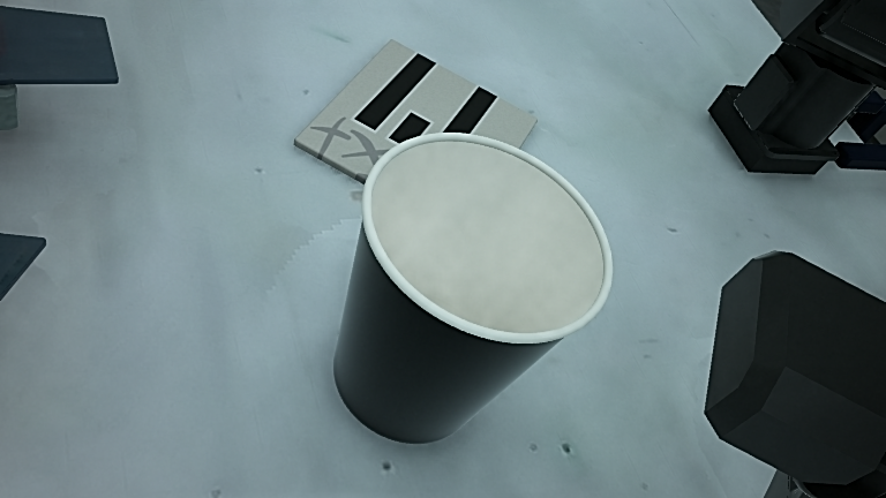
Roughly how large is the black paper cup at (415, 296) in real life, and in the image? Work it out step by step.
Actual span ≈ 11.2 cm
Edges: (333, 364), (561, 176)
Span in the image = √((561 − 333)² + (364 − 176)²) = 296 px
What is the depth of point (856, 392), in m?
0.202
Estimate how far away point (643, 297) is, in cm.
40.5
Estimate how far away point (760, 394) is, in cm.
20.1
